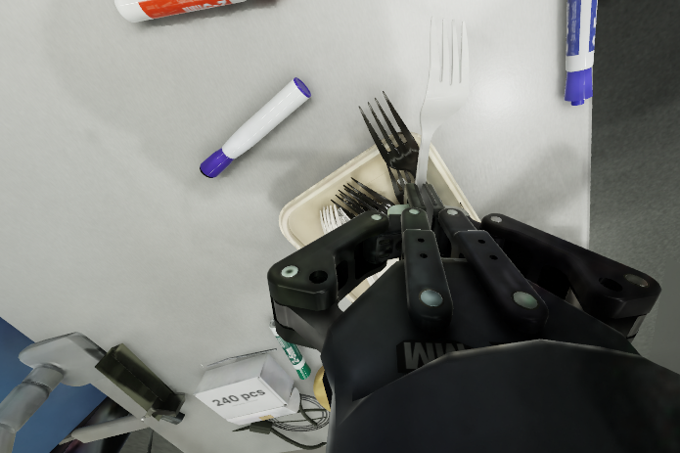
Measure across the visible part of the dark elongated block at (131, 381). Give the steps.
True size ≈ 14.5 cm
Edges: (102, 357), (173, 416)
Apparent size = √((173 − 102)² + (416 − 357)²) = 92 px
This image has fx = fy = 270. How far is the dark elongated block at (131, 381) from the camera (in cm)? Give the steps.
Distance from the camera = focal length × true size ÷ apparent size = 270 × 14.5 ÷ 92 = 42.6 cm
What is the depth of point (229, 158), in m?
0.25
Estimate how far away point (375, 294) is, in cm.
8.3
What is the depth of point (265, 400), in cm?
39.5
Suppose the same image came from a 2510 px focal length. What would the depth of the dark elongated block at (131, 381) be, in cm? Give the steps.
Distance from the camera = focal length × true size ÷ apparent size = 2510 × 14.5 ÷ 92 = 395.6 cm
